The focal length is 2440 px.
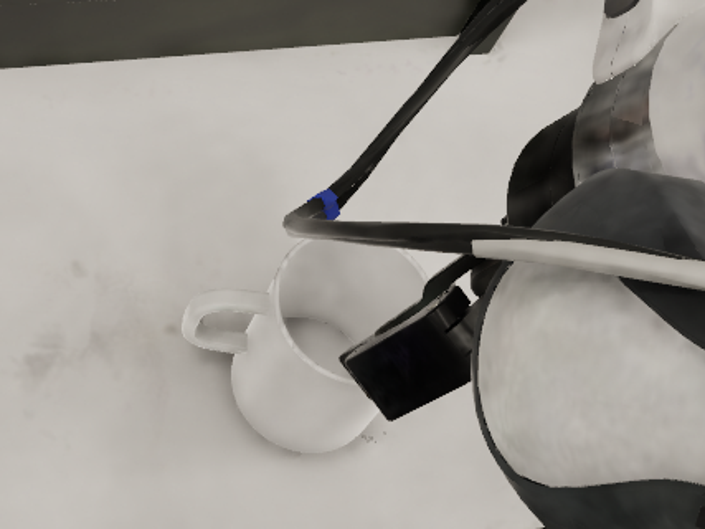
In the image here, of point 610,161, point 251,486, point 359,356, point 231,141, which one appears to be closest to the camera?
point 610,161

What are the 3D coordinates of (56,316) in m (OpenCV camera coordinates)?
(-0.125, 0.022, 1.031)

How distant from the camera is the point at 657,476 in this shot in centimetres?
58.9

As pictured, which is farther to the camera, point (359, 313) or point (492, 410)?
point (359, 313)

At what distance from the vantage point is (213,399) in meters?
1.03

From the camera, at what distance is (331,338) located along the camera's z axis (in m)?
1.06

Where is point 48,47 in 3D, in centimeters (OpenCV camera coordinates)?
(-13.3, -9.5, 106.7)

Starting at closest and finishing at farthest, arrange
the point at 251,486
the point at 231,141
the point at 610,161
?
the point at 610,161, the point at 251,486, the point at 231,141

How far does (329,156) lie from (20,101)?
141 millimetres

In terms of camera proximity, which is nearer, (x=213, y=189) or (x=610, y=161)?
(x=610, y=161)

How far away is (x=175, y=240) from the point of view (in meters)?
1.06

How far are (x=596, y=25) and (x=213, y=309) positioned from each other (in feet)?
0.97

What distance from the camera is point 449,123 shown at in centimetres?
112.9

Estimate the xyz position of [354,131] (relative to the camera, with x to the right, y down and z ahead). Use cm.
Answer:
(0.1, -6.1, 111.3)

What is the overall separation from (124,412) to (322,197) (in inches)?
10.53

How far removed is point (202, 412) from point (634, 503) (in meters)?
0.46

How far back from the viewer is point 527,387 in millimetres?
619

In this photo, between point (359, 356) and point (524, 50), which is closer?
point (359, 356)

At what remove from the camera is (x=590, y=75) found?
116.4cm

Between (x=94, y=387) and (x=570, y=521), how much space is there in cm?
43.4

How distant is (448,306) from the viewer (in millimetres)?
811

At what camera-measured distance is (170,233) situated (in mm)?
1063

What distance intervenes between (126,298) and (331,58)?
6.39 inches
